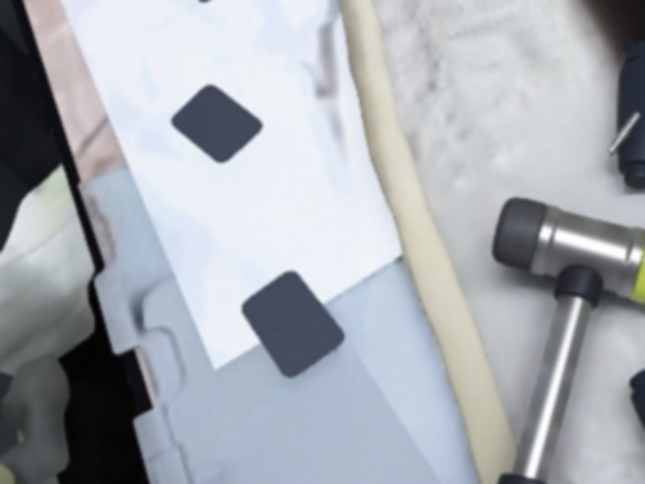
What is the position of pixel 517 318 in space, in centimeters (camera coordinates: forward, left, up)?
(38.0, -6.8, -2.7)

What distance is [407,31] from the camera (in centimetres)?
45.2

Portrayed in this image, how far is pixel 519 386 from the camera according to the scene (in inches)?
14.50

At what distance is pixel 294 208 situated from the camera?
43.2 cm

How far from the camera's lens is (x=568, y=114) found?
1.346 feet

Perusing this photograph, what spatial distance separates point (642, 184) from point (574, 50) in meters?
0.071

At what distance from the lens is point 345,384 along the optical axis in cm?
39.3

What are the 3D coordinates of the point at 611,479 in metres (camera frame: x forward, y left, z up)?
(0.345, -0.092, -0.076)

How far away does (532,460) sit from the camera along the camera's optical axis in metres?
0.334

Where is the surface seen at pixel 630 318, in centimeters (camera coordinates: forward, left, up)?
(36.7, -10.4, -2.6)

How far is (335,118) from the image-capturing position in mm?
444

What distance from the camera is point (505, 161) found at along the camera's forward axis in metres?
0.410

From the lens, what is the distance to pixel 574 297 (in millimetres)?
352
